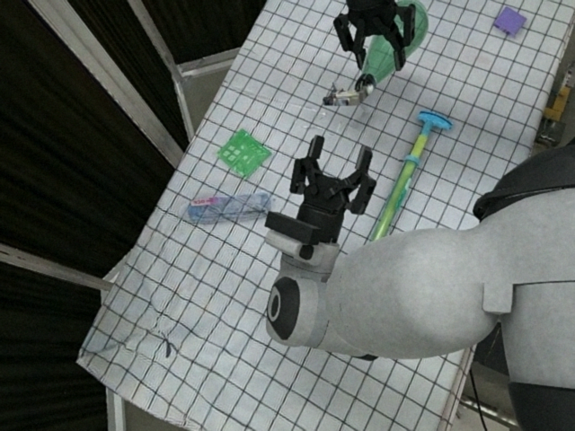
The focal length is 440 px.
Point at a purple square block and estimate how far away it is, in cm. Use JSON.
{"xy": [509, 21], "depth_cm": 103.0}
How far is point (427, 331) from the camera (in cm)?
31.1
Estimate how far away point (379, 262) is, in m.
0.346
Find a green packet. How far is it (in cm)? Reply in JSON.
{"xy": [245, 159], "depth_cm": 101.0}
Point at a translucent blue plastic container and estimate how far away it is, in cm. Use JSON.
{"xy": [222, 205], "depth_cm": 97.0}
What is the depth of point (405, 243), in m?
0.334
